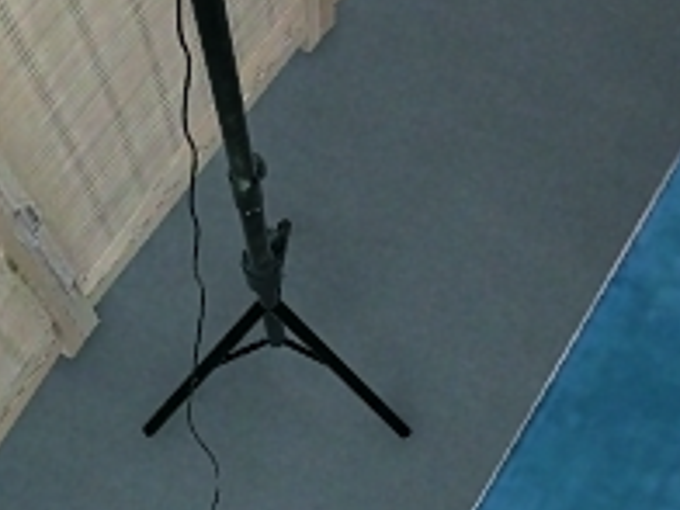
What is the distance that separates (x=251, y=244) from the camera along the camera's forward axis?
120.7 cm

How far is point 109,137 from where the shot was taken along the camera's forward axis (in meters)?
1.372

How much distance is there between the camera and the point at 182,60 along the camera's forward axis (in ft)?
4.663

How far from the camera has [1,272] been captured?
1.328m

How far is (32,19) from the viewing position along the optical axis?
1120 mm

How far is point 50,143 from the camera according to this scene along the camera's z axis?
127.0 cm

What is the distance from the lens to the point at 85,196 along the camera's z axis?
4.596 ft
